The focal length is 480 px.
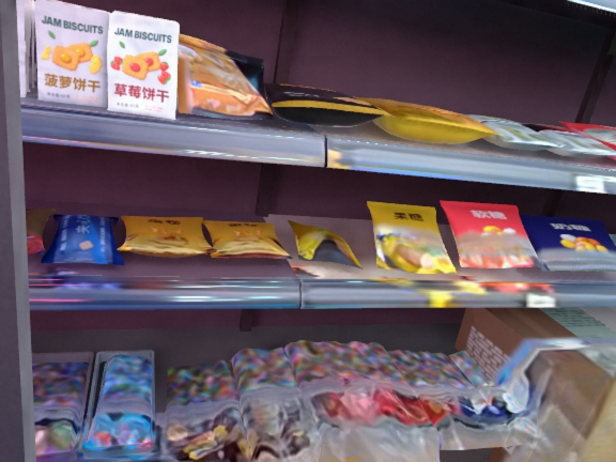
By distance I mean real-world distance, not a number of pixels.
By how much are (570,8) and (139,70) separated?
97.2cm

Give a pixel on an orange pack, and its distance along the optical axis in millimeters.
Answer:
[202, 74], 775 millimeters

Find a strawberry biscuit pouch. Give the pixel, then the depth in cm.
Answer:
(141, 44), 71.1 cm

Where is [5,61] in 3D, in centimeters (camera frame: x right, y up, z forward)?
(-20.8, 11.7, 33.2)

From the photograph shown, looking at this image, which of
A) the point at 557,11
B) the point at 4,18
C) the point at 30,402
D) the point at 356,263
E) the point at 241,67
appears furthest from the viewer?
the point at 557,11

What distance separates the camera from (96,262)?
0.81 metres

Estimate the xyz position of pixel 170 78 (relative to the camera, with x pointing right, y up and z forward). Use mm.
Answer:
(-206, 228, 723)

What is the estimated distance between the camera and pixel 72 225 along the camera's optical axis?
83.9 cm

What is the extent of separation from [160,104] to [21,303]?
40.3 centimetres

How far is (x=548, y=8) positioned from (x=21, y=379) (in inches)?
50.84

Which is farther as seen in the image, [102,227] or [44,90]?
[102,227]

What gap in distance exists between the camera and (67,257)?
31.56 inches

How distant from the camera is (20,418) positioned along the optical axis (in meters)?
0.43

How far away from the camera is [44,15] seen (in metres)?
0.68

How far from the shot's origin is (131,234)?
2.958 feet

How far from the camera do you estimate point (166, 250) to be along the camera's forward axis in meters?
0.87

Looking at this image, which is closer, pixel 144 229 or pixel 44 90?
pixel 44 90

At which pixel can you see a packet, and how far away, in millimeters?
(79, 235), 826 millimeters

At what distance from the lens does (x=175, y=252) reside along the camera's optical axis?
2.870ft

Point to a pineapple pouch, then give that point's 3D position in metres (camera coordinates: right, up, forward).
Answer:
(64,34), at (-0.350, 0.283, 0.693)

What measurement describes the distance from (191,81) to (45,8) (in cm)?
22.0
